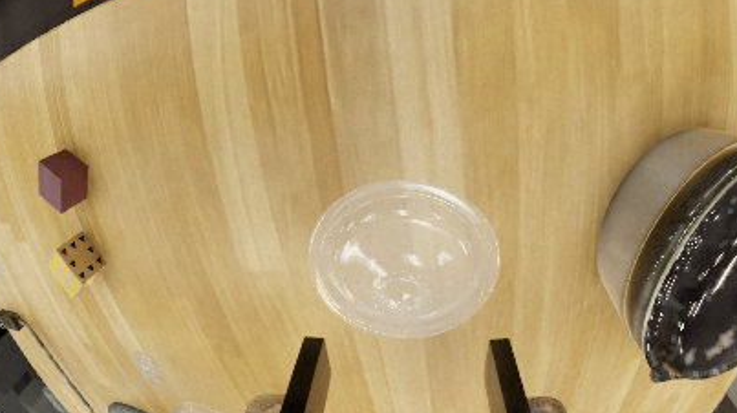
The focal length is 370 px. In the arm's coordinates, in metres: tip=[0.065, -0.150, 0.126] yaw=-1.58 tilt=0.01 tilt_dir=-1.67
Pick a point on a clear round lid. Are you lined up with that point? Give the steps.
Clear round lid: pixel (359, 251)
Spot straight below the gripper: (407, 306)
Error right in the image ≈ -0.021 m
Error up in the image ≈ 0.018 m
Image right, in the arm's axes = (cos(yaw), sin(yaw)) = (cos(-1.58), sin(-1.58)) = (-0.009, -1.000)
Image up, in the arm's axes = (-sin(yaw), cos(yaw)) = (1.000, -0.009)
Move = error right * image right + error up * image up = -0.021 * (-0.009, -1.000) + 0.018 * (1.000, -0.009) = (0.018, 0.021) m
Goal = tip + move = (0.065, -0.150) + (0.018, 0.021) = (0.083, -0.129) m
Length of the move = sqrt(0.018^2 + 0.021^2) = 0.028 m
Lined up (within 0.02 m)? 0.028 >= 0.02, so no
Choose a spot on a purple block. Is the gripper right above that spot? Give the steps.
Purple block: pixel (63, 194)
Spot straight below the gripper: (407, 306)
Error right in the image ≈ -0.202 m
Error up in the image ≈ 0.040 m
Image right, in the arm's axes = (cos(yaw), sin(yaw)) = (cos(-1.58), sin(-1.58)) = (-0.009, -1.000)
Image up, in the arm's axes = (-sin(yaw), cos(yaw)) = (1.000, -0.009)
Move = error right * image right + error up * image up = -0.202 * (-0.009, -1.000) + 0.040 * (1.000, -0.009) = (0.042, 0.202) m
Goal = tip + move = (0.065, -0.150) + (0.042, 0.202) = (0.107, 0.052) m
Length of the move = sqrt(0.042^2 + 0.202^2) = 0.206 m
Lined up (within 0.02 m)? 0.206 >= 0.02, so no
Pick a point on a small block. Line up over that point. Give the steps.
Small block: pixel (75, 273)
Spot straight below the gripper: (407, 306)
Error right in the image ≈ -0.215 m
Error up in the image ≈ -0.014 m (measured parallel to the ground, though from here the point appears above the landing spot)
Image right, in the arm's axes = (cos(yaw), sin(yaw)) = (cos(-1.58), sin(-1.58)) = (-0.009, -1.000)
Image up, in the arm's axes = (-sin(yaw), cos(yaw)) = (1.000, -0.009)
Move = error right * image right + error up * image up = -0.215 * (-0.009, -1.000) + (-0.014) * (1.000, -0.009) = (-0.012, 0.215) m
Goal = tip + move = (0.065, -0.150) + (-0.012, 0.215) = (0.053, 0.065) m
Length of the move = sqrt((-0.012)^2 + 0.215^2) = 0.215 m
Lined up already (within 0.02 m)? 0.215 >= 0.02, so no
